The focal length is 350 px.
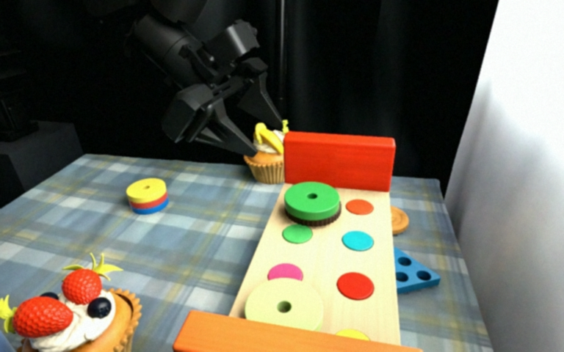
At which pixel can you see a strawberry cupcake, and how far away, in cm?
[56, 328], 20.1 cm

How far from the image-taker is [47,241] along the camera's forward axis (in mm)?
366

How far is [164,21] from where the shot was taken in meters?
0.41

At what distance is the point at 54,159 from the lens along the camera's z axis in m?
0.65

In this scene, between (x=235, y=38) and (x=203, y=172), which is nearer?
(x=235, y=38)

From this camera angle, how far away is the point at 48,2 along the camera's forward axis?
2.610 feet

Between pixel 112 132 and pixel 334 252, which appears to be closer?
pixel 334 252

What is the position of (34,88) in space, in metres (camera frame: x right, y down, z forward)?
(-0.682, -0.242, 0.970)

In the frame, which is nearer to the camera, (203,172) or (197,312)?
(197,312)

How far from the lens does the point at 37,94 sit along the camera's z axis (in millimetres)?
997

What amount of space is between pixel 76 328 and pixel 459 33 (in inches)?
26.25

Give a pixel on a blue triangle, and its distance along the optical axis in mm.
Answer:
(418, 268), 302 mm

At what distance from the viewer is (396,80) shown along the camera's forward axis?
706mm

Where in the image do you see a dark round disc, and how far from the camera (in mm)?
(301,222), 265 mm

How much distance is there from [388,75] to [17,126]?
0.69 m

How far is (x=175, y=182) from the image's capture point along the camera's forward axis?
465 millimetres

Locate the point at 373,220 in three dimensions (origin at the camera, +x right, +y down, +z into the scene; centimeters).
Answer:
(7.0, 3.4, 27.2)

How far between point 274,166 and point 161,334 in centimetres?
22.3

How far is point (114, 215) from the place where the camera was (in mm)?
402

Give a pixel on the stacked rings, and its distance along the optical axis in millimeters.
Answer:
(142, 195), 393 millimeters

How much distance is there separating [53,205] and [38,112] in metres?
0.86
